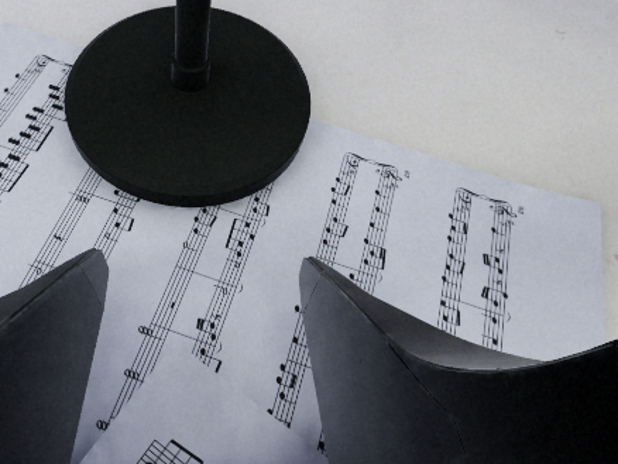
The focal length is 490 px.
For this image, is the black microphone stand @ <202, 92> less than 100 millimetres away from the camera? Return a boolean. false
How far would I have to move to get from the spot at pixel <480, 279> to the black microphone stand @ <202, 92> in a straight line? 141 millimetres
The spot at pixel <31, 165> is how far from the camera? 192 millimetres
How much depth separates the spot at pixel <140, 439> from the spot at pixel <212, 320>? 28 millimetres
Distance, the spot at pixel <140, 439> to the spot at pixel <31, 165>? 122 millimetres
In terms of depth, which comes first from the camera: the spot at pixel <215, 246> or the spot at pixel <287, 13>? the spot at pixel <215, 246>
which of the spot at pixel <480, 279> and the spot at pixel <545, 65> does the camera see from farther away the spot at pixel <545, 65>
